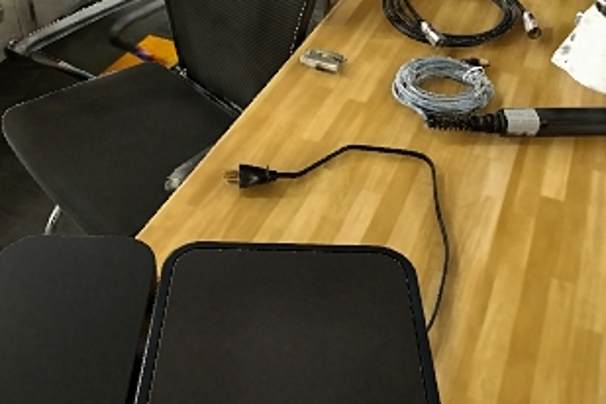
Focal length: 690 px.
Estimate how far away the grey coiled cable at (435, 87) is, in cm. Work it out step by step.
Actual size ~ 14.3 cm
Edges: (396, 87), (493, 87)
Size in the image = 493 - 396 = 97 px
Distance from the camera = focal length * actual size / size in the image = 690 * 14.3 / 97 = 101.7 cm
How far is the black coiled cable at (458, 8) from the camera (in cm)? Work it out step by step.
Actual size ~ 24.6 cm
Edges: (384, 12), (521, 5)
Size in the image = sqrt((521 - 384)**2 + (12 - 5)**2) = 137 px
Distance from the camera = focal length * actual size / size in the image = 690 * 24.6 / 137 = 123.9 cm
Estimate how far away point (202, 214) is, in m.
0.801
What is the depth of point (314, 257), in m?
0.331
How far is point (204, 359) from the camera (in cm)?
28.5
